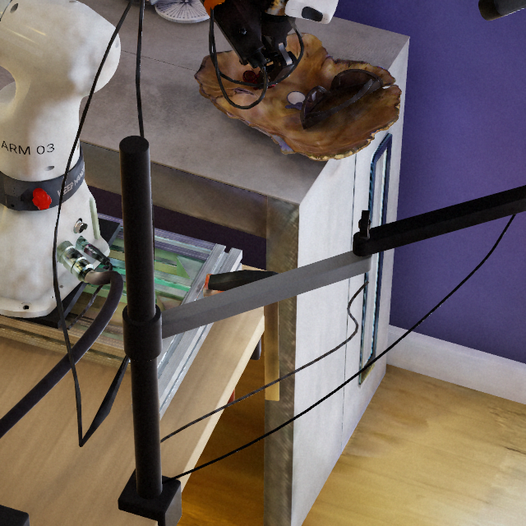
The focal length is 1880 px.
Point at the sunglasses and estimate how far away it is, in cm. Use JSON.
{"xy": [340, 82], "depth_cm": 279.2}
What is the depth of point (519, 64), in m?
2.953
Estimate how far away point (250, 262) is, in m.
3.472
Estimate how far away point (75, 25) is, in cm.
219.1
